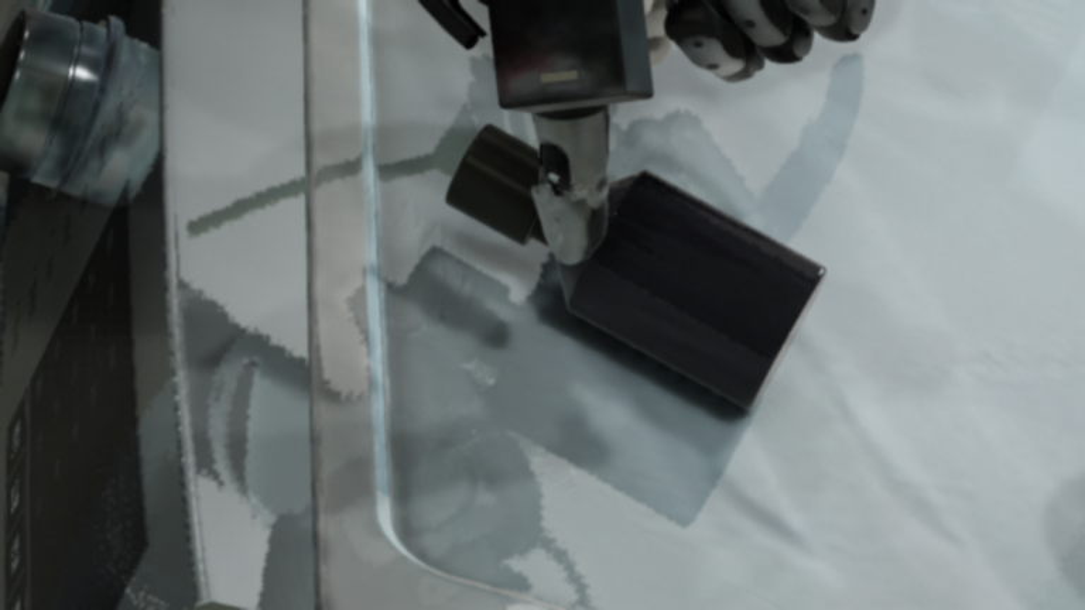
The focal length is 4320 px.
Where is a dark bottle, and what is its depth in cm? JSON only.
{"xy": [683, 312], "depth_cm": 109.7}
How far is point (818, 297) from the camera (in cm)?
118.0
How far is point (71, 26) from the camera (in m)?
1.22
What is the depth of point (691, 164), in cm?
121.2
